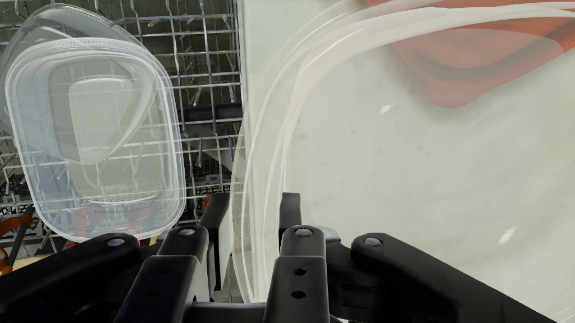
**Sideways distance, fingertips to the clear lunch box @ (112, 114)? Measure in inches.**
Estimate: 7.2in to the left.

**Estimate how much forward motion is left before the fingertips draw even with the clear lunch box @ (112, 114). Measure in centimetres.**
The clear lunch box @ (112, 114) is 33.3cm ahead.

